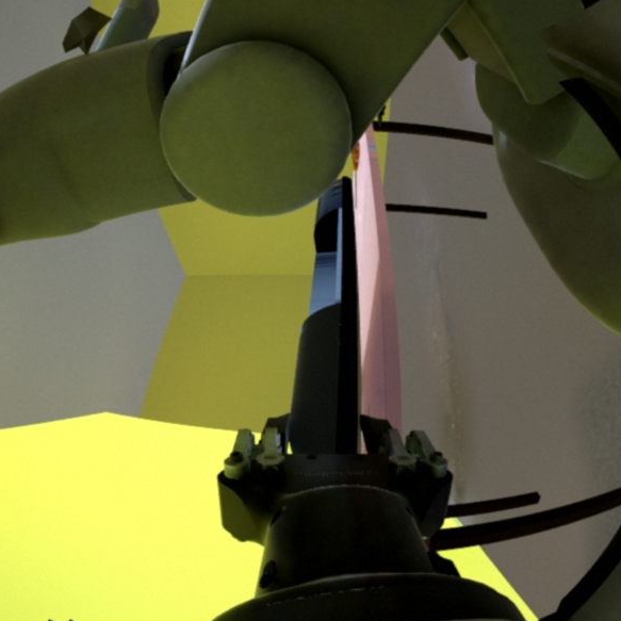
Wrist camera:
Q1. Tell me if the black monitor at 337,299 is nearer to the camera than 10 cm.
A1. no

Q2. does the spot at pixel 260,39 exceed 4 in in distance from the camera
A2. yes

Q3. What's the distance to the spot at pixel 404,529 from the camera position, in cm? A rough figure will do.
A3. roughly 7 cm

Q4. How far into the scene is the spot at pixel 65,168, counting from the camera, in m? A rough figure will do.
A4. roughly 0.25 m

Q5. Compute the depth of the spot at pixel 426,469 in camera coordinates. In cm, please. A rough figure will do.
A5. roughly 11 cm

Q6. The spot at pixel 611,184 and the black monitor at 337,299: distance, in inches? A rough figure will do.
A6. roughly 11 in

